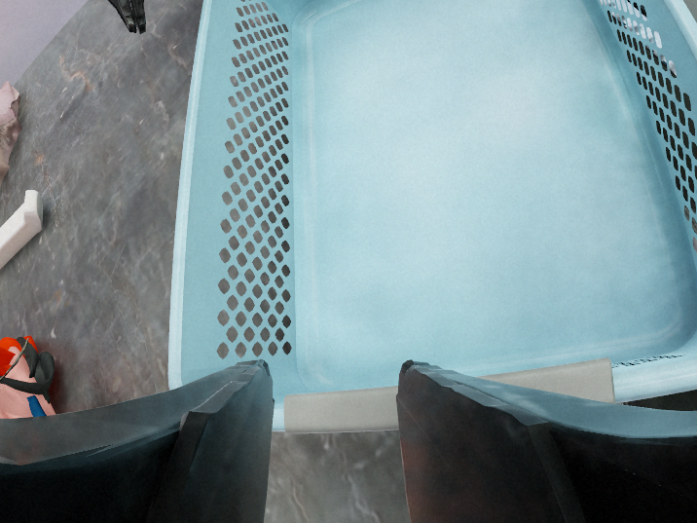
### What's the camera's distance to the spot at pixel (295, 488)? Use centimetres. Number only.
23.9

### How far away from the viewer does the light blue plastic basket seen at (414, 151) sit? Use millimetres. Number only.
261

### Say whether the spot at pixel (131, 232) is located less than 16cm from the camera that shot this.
No.

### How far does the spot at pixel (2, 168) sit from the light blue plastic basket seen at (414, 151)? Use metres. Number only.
0.551

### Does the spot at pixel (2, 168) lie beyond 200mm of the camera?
Yes.

